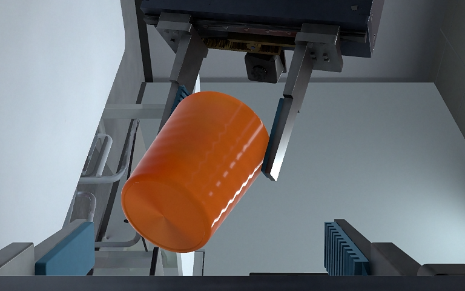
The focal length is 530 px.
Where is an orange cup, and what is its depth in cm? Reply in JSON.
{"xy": [194, 183], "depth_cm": 26.9}
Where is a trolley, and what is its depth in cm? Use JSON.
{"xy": [138, 153], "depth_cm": 165.7}
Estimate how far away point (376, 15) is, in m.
0.341
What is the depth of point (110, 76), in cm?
101.6
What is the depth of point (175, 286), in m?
0.084
